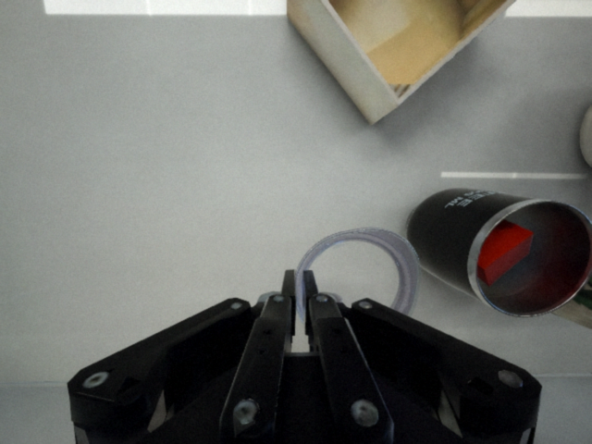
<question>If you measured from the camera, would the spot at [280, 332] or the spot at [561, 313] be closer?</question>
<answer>spot at [280, 332]</answer>
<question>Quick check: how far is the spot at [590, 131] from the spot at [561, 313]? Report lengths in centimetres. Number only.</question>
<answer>18.5</answer>
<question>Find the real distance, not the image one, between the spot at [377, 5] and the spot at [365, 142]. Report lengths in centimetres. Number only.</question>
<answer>12.4</answer>
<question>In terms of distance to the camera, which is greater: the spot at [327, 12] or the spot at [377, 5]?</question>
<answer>spot at [377, 5]</answer>
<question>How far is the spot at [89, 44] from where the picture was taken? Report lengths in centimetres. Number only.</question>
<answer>22.6</answer>
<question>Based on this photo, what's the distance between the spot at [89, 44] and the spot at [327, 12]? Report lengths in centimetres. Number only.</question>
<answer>23.3</answer>
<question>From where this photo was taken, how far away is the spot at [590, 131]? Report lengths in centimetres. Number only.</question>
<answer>23.0</answer>
